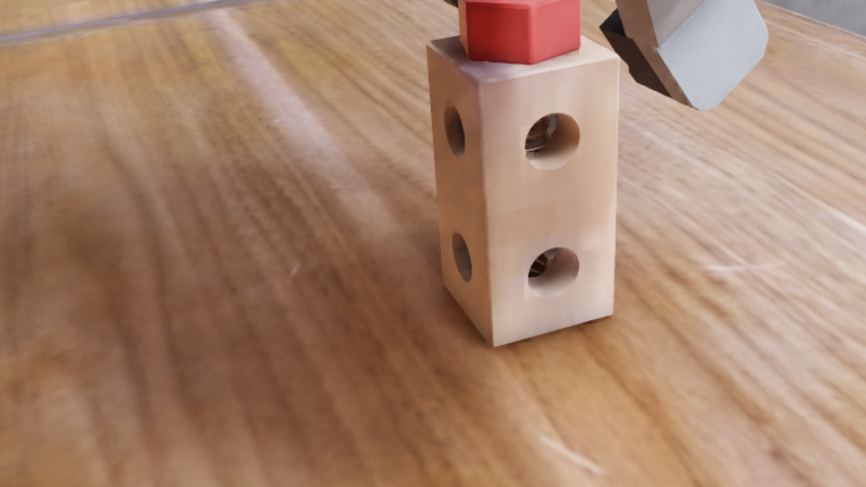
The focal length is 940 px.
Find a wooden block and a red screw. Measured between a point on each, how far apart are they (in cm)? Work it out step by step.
Wooden block: pixel (535, 232), depth: about 19.2 cm
Red screw: pixel (518, 1), depth: about 17.6 cm
Difference in the image plane: about 4.4 cm
Depth difference = 19.2 - 17.6 = 1.6 cm
Distance = sqrt(difference in the image plane^2 + depth difference^2) = sqrt(4.4^2 + 1.6^2) = 4.7 cm
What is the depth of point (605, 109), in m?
0.186
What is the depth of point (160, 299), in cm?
23.0
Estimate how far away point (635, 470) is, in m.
0.168
